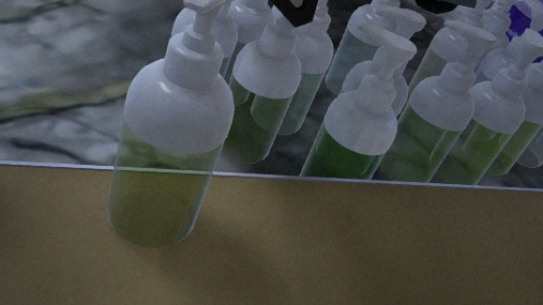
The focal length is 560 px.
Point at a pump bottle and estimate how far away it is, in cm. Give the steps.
Location: (160, 143)
Edge pixels: (119, 143), (214, 169)
Size in the image = √((214 - 119)² + (169 - 143)²) = 98 px
Actual size ≈ 5.0 cm
Distance from the camera = focal length × actual size / size in the image = 560 × 5.0 / 98 = 28.6 cm
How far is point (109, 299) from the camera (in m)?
0.278
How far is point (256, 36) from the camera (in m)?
0.494
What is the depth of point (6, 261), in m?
0.278
